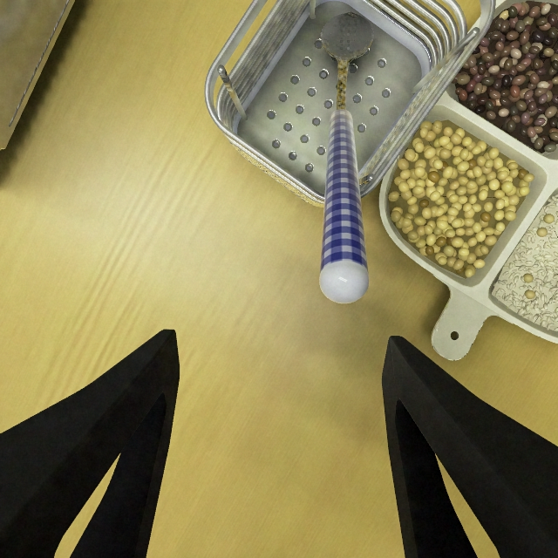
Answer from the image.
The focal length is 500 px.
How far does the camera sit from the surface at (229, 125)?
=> 24.5 centimeters
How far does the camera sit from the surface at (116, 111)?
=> 28.8 centimeters
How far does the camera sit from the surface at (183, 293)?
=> 30.0 centimeters
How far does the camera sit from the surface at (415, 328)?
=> 30.0 centimeters
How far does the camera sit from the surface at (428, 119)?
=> 27.8 centimeters
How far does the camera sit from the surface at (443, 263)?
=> 27.9 centimeters
